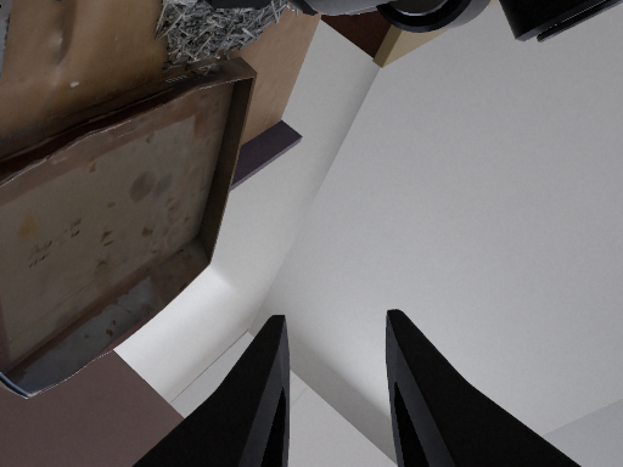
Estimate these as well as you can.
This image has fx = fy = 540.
What's the depth to the spot at pixel [46, 268]?
Answer: 57.7 centimetres.
What's the depth to the shallow rectangular tray @ [134, 238]?
Answer: 67.9 centimetres.
What's the depth to the spot at pixel [117, 291]?
Answer: 70.4 centimetres.
What's the depth to the spot at pixel [99, 429]?
Answer: 172.5 centimetres.
What's the depth to the spot at pixel [13, 221]?
Answer: 51.1 centimetres.
What's the depth to the spot at pixel [183, 259]?
Answer: 77.5 centimetres.
Any idea how far the spot at pixel [13, 221] is from the shallow rectangular tray @ [134, 238]?
Answer: 17.8 centimetres.
closest to cam between the spot at pixel [105, 414] and the spot at pixel [156, 270]?
Answer: The spot at pixel [156, 270].
